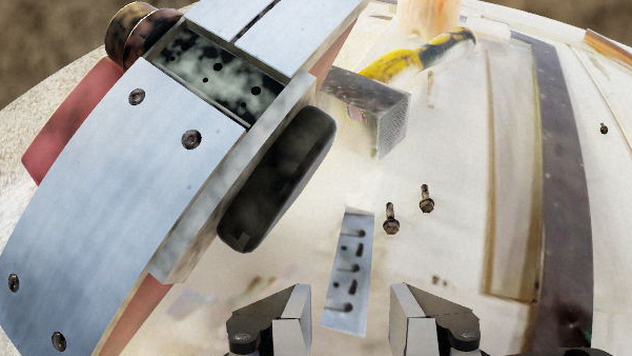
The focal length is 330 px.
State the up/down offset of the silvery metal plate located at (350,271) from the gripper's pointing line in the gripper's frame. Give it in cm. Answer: up by 0.5 cm
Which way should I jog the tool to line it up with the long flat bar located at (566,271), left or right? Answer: right
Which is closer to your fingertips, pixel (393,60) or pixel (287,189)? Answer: pixel (287,189)
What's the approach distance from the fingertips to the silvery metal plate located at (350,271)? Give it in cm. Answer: 5.2 cm
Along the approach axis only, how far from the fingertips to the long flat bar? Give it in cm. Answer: 4.5 cm
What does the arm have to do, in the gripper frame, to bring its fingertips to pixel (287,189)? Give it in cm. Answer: left by 2.7 cm, up by 5.2 cm, forward by 1.0 cm
